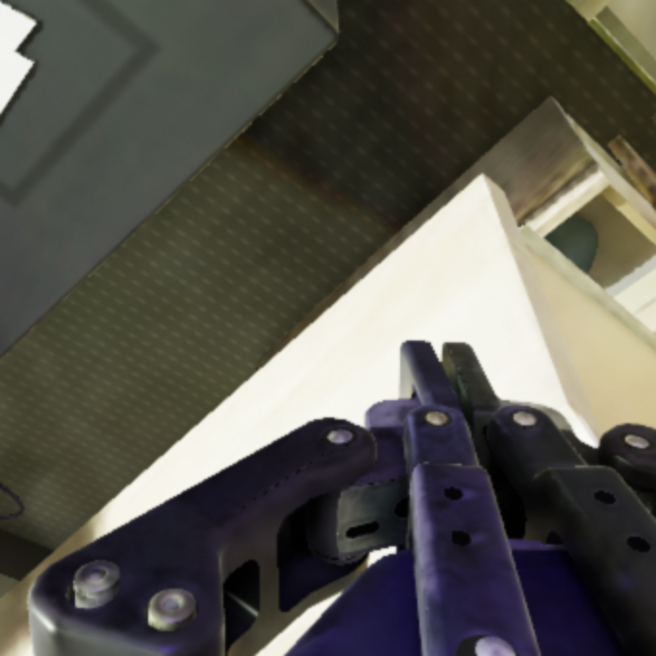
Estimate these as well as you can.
Of point x=322, y=487 and point x=345, y=389, nearest the camera position is point x=322, y=487.
The distance from the camera to point x=339, y=499 is 5 in.
Point x=189, y=462 and point x=345, y=389 sit about 6 in from each other.
The camera's distance to point x=372, y=474 comes out to 5 in.
Point x=610, y=212 and point x=322, y=487 are 36 in apart.
Relative to the camera, point x=610, y=212 sits at a depth of 36 in.
